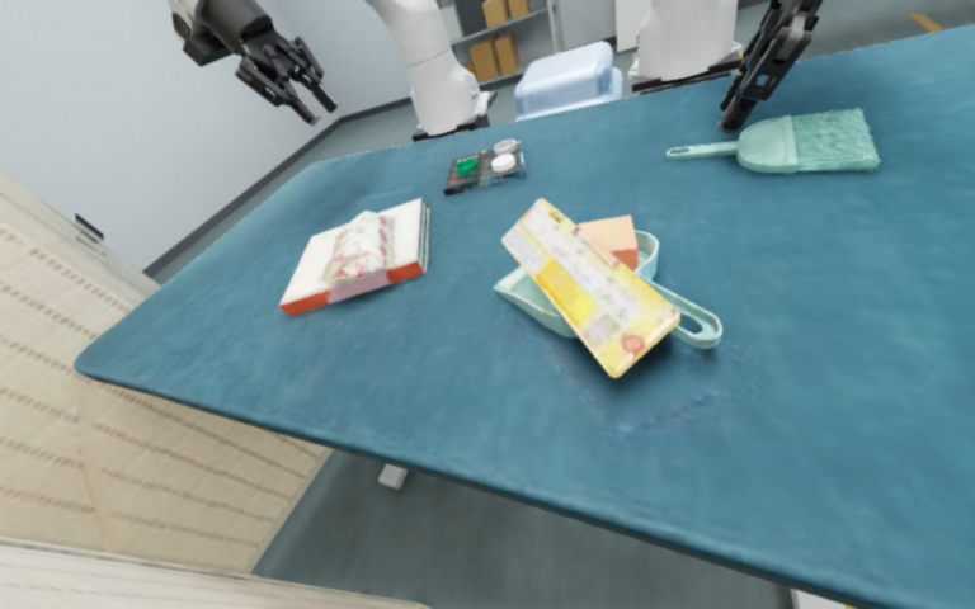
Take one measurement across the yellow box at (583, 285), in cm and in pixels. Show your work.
True span ≈ 6.4 cm
Edges: (558, 311), (614, 255)
Span in the image = √((614 - 558)² + (311 - 255)²) = 79 px
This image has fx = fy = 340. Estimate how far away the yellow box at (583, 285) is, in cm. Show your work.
Depth = focal length × true span / span in the image = 340 × 6.4 / 79 = 27.5 cm
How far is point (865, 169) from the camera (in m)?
0.34
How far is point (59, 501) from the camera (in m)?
0.62
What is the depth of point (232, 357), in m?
0.45
